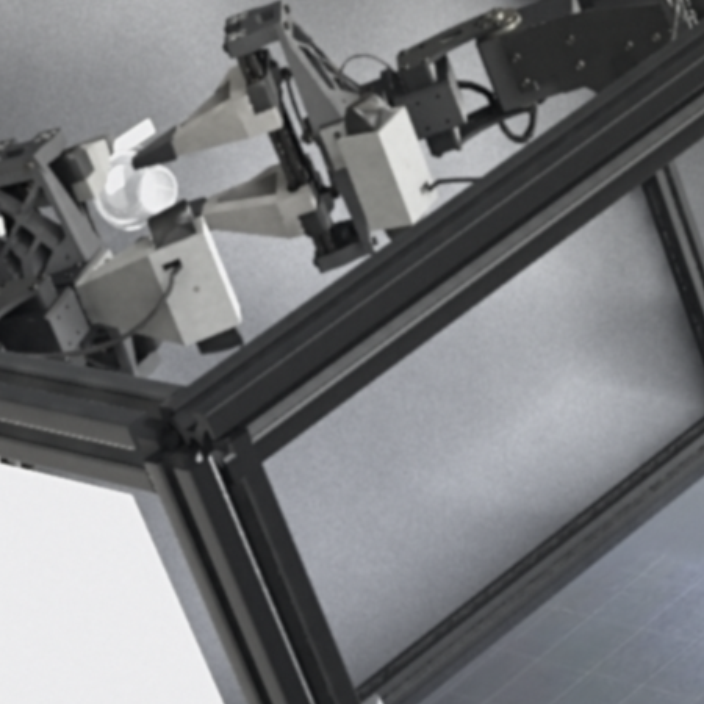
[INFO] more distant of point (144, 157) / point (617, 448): point (617, 448)
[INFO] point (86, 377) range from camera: 84 cm
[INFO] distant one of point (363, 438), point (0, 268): point (363, 438)
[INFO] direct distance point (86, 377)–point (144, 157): 108 cm
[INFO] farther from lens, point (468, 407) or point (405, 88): point (468, 407)
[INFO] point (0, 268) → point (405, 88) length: 25 cm
